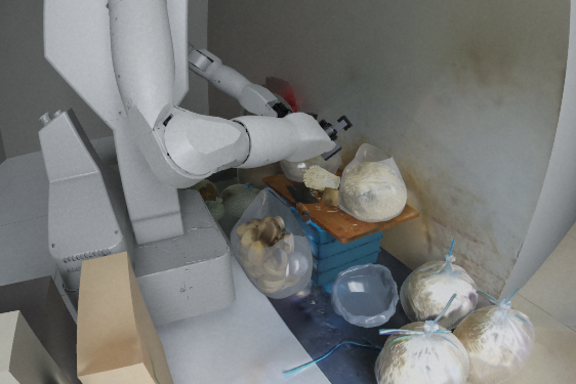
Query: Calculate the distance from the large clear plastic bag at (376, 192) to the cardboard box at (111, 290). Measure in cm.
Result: 74.0
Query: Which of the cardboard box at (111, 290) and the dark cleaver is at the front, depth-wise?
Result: cardboard box
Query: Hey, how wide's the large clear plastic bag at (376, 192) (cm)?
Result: 23.1
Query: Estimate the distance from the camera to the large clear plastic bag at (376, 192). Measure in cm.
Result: 91.1
